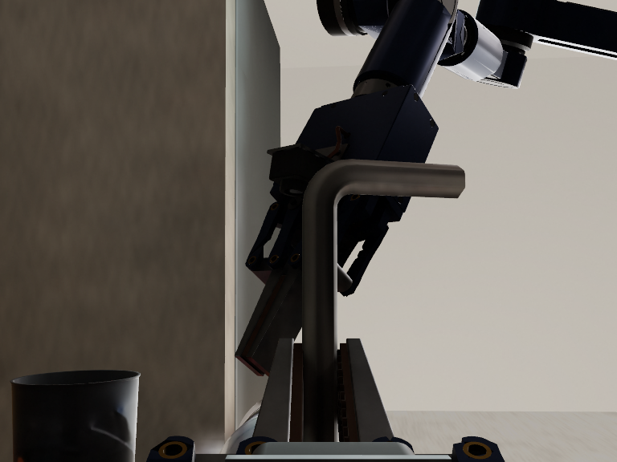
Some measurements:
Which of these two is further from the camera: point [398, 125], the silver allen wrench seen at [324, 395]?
My answer is point [398, 125].
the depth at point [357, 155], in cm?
Its depth is about 39.5 cm.
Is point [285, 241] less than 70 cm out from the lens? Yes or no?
Yes.
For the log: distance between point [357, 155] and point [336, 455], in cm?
About 32.4 cm, straight-line.
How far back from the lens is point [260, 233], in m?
Depth: 0.408 m.
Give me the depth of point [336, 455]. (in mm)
Maybe 80 mm.
